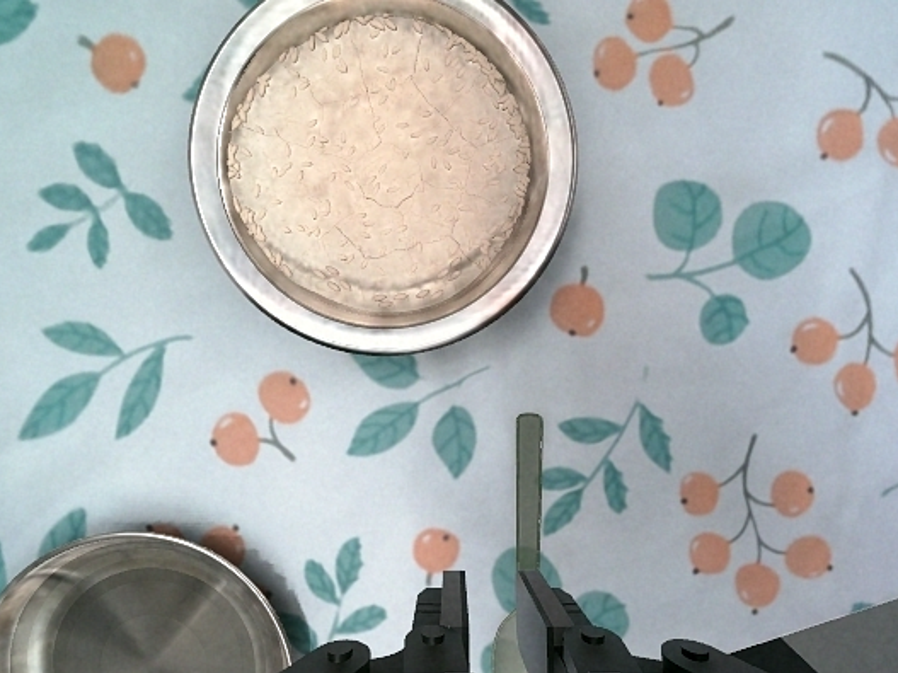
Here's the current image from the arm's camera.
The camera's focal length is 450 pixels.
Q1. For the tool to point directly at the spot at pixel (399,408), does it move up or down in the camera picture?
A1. up

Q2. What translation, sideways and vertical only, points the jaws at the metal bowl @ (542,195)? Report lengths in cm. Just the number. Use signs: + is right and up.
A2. [+2.1, +13.4]

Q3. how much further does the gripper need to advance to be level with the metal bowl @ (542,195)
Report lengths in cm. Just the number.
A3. 1.3

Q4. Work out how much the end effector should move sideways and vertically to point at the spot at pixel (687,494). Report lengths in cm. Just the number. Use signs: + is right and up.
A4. [+9.7, +1.9]

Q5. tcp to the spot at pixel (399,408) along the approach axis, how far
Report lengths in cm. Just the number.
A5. 6.5

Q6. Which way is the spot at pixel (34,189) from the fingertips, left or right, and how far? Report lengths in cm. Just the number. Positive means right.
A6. -19.0

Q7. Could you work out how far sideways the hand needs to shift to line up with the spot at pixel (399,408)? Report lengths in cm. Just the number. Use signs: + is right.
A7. -3.4

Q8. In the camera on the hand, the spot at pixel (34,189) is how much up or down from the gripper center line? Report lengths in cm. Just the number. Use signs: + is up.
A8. +15.1

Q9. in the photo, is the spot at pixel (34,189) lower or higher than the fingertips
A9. higher

